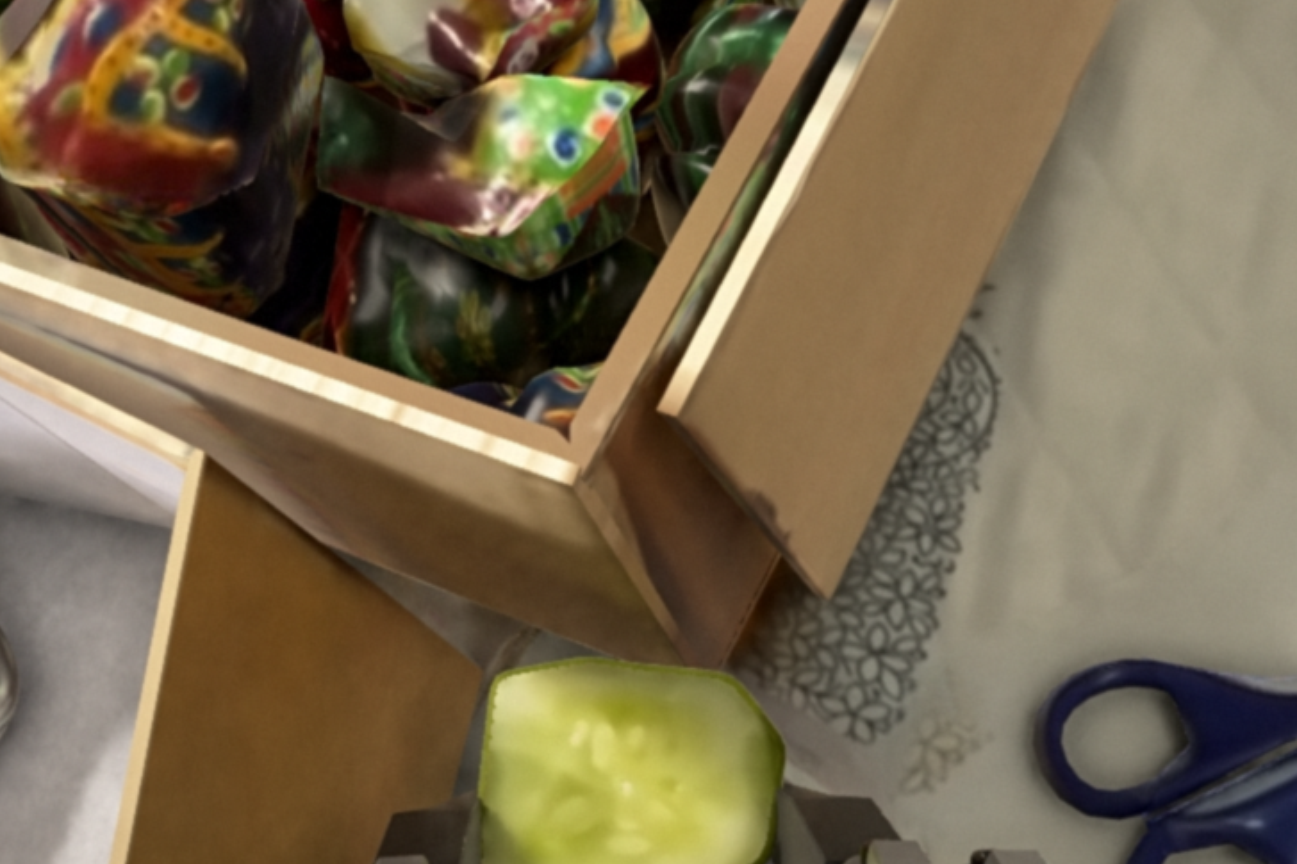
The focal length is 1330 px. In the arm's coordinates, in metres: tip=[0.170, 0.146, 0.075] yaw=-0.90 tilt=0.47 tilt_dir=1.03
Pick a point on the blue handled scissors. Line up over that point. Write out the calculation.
Blue handled scissors: at (1237, 718)
Spot straight below the gripper: (654, 823)
Offset right in the image ≈ 0.124 m
Offset up in the image ≈ 0.019 m
Image right, in the arm's axes = (cos(yaw), sin(yaw)) = (cos(-0.90), sin(-0.90)) = (0.622, -0.783)
Image up, in the arm's axes = (-sin(yaw), cos(yaw)) = (0.783, 0.622)
Move = offset right × image right + offset up × image up = 0.124 × (0.622, -0.783) + 0.019 × (0.783, 0.622) = (0.092, -0.085) m
New position = tip + move = (0.170, 0.146) + (0.092, -0.085) = (0.262, 0.061) m
Distance to move = √(0.092² + (-0.085)²) = 0.125 m
Lined up to begin with (within 0.02 m)? 0.125 ≥ 0.02, so no
